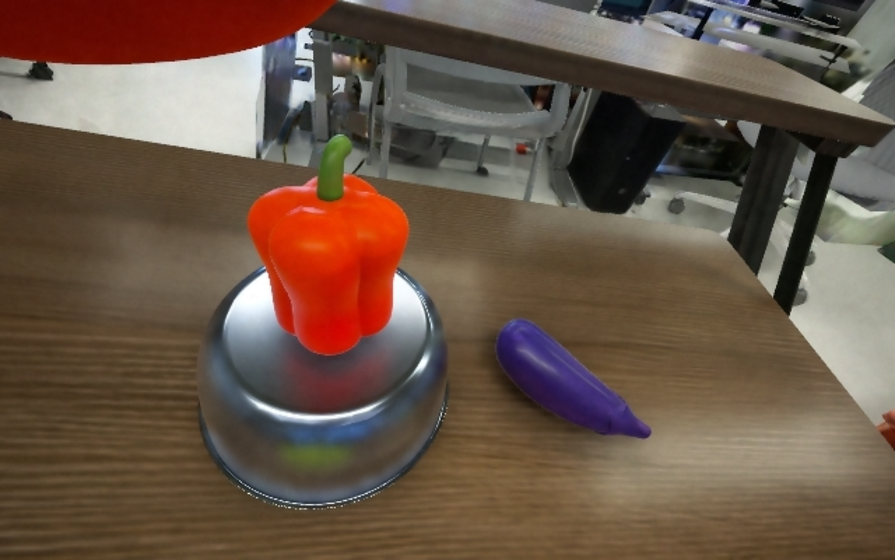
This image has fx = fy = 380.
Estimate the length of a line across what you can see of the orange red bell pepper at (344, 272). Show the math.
Actual size: about 6.0 cm
Endpoints: (281, 187), (384, 326)
Size in pixels = sqrt((384 - 281)^2 + (326 - 187)^2) = 173 px
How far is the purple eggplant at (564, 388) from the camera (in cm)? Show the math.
Actual size: about 7.7 cm
Endpoints: (499, 331), (618, 435)
Size in pixels = sqrt((618 - 499)^2 + (435 - 331)^2) = 158 px
Distance = focal length * actual size / size in pixels = 380 * 7.7 / 158 = 18.5 cm
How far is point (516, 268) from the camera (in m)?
0.27
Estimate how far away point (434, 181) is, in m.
1.62
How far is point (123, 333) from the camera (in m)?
0.18
